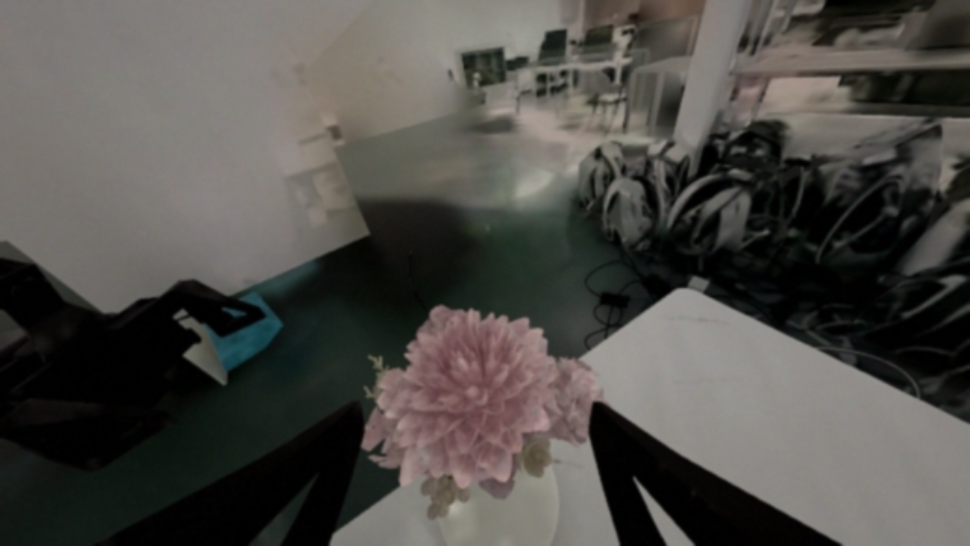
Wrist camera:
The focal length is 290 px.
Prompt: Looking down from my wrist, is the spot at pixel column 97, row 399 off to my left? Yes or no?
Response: yes

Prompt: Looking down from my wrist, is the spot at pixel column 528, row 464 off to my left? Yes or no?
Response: no

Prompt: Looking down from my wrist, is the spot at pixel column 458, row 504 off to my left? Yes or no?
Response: yes

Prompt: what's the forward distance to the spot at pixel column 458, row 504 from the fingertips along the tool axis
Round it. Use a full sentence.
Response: To be level with the spot at pixel column 458, row 504, the gripper must still advance 6 cm.

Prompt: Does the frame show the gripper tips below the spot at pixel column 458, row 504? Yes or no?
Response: No.

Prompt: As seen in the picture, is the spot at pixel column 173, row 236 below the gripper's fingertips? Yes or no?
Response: No.

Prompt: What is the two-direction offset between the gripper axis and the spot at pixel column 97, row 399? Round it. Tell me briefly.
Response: You'd move 31 cm left and 9 cm down.

